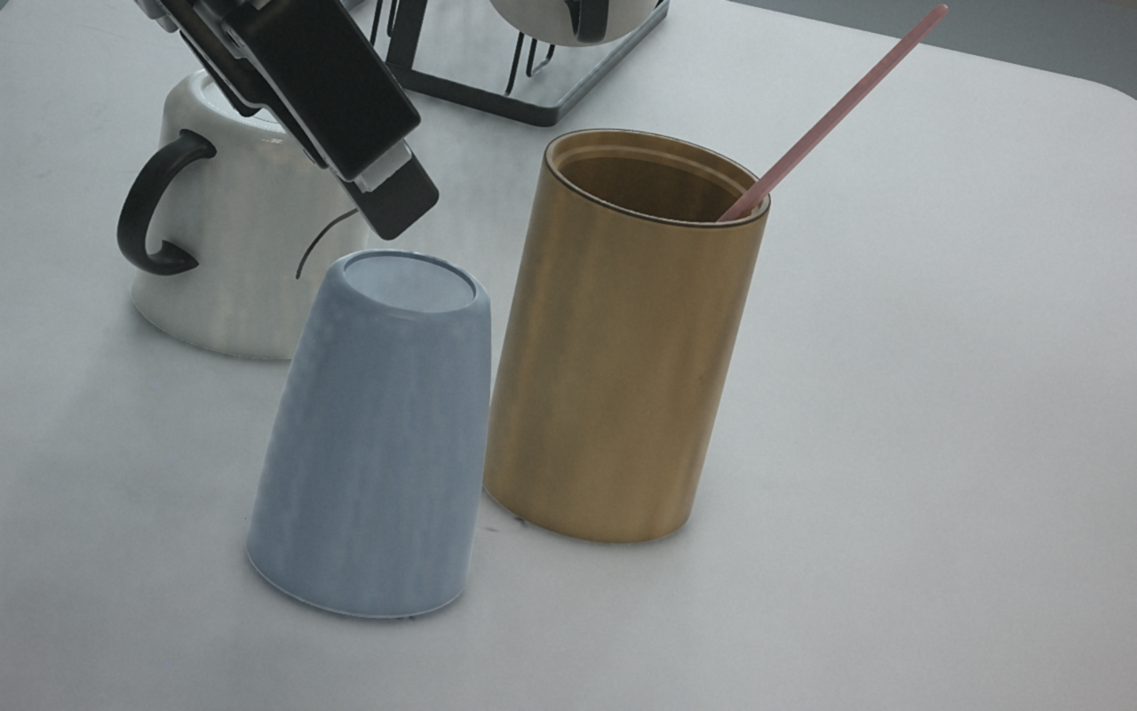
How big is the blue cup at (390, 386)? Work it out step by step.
Physical size ≈ 12.3 cm
Endpoints: (345, 613), (417, 252)
Size in the image = √((417 − 345)² + (613 − 252)²) = 368 px
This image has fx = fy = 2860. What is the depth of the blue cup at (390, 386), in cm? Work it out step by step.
Depth = focal length × physical size ÷ size in the image = 2860 × 12.3 ÷ 368 = 95.6 cm
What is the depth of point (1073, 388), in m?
1.252
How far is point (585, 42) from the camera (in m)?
1.358
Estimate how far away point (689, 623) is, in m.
1.000
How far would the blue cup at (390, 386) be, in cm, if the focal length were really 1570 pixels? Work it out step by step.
Depth = focal length × physical size ÷ size in the image = 1570 × 12.3 ÷ 368 = 52.5 cm
